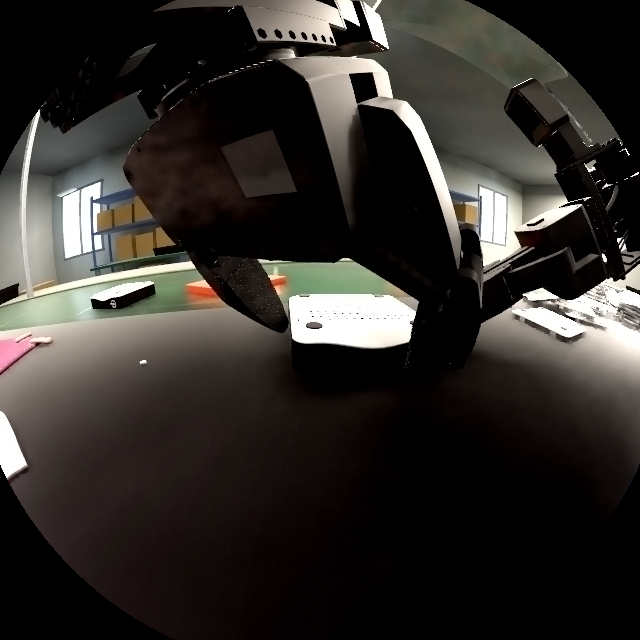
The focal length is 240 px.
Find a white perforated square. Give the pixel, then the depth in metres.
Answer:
(535, 314), 0.241 metres

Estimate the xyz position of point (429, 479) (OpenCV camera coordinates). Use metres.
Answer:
(0.044, 0.064, 0.076)

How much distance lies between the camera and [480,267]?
0.223 feet

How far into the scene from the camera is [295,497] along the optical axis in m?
0.072

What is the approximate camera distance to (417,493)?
0.070m

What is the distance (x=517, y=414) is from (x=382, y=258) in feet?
0.416

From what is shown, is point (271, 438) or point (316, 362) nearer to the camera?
point (271, 438)

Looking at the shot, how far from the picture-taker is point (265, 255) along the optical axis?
6.4 centimetres

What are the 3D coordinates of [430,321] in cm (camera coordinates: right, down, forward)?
(3.8, 0.1, 7.8)

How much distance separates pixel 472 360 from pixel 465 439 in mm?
91

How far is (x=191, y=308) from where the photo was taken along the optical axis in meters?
0.302

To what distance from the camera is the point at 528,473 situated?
6.4 cm

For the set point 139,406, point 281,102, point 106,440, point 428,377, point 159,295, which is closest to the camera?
point 281,102

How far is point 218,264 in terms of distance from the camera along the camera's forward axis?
123 mm

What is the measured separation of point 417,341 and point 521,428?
8.5 centimetres

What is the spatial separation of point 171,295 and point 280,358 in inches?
12.74

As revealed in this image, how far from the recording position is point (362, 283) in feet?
1.467

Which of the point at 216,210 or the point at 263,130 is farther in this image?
the point at 216,210
